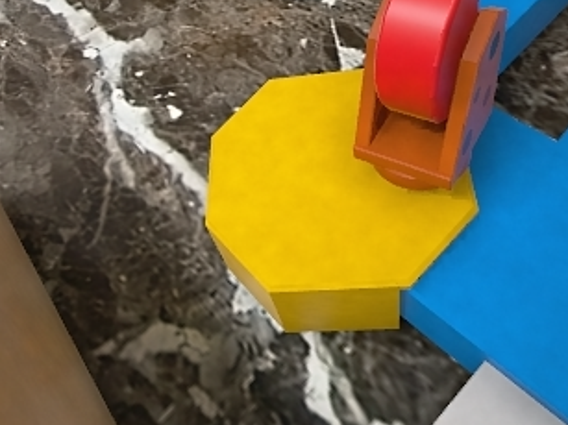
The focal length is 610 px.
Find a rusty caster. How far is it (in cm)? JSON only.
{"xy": [428, 58], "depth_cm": 9.3}
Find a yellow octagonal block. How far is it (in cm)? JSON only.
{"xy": [317, 259], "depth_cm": 11.2}
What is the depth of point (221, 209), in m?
0.122
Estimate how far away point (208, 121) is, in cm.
16.8
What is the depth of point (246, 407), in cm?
12.2
